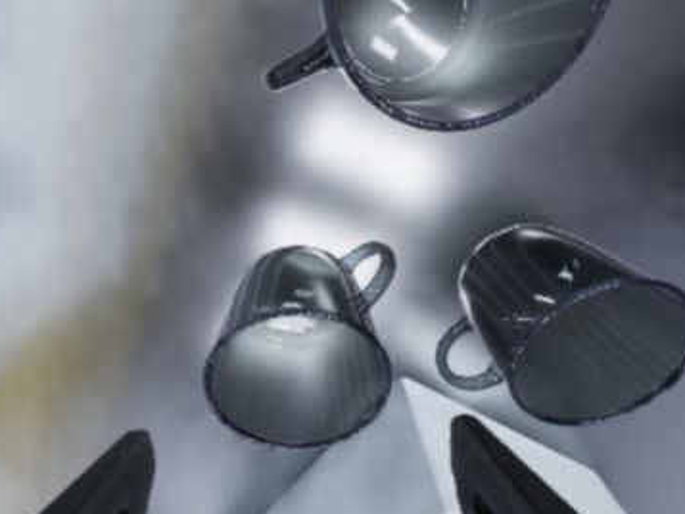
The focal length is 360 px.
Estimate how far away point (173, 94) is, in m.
0.117
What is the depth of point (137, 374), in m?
0.164
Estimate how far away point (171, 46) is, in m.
0.112
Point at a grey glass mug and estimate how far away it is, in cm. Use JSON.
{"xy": [601, 325], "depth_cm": 13.4}
